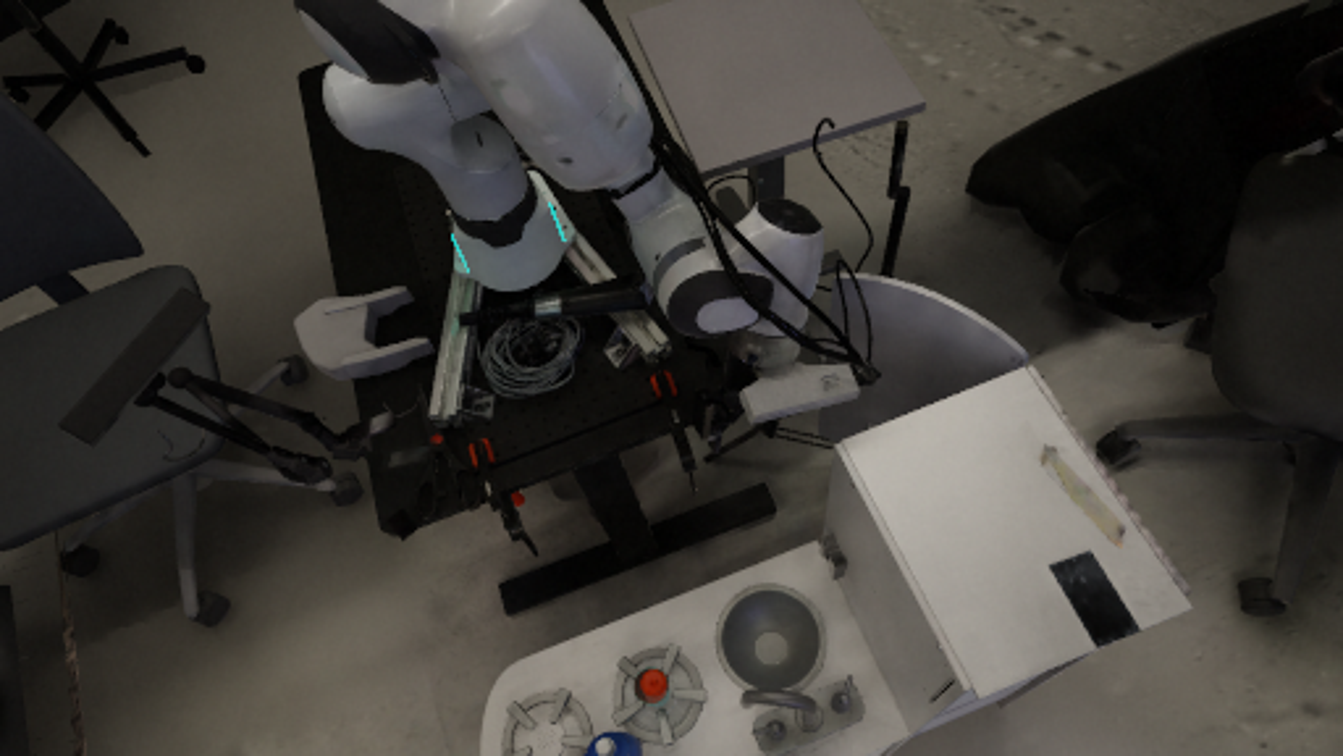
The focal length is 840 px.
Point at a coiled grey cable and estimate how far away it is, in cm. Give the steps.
Location: (494, 342)
Edge pixels: (477, 358), (576, 358)
Apparent size = 576 - 477 = 99 px
Real size ≈ 14.5 cm
Depth = focal length · real size / apparent size = 840 · 14.5 / 99 = 123.0 cm
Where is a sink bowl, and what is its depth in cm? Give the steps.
Location: (782, 636)
Edge pixels: (716, 637), (826, 637)
Apparent size = 826 - 716 = 110 px
Real size ≈ 16.1 cm
Depth = focal length · real size / apparent size = 840 · 16.1 / 110 = 122.9 cm
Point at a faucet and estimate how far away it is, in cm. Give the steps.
Location: (748, 702)
Edge pixels: (742, 693), (818, 712)
Apparent size = √((818 - 742)² + (712 - 693)²) = 78 px
Real size ≈ 9.8 cm
Depth = focal length · real size / apparent size = 840 · 9.8 / 78 = 105.5 cm
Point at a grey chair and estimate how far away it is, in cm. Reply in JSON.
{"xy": [1286, 276], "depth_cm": 141.4}
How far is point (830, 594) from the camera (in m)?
1.265
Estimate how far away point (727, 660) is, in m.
1.240
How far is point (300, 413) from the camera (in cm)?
113.7
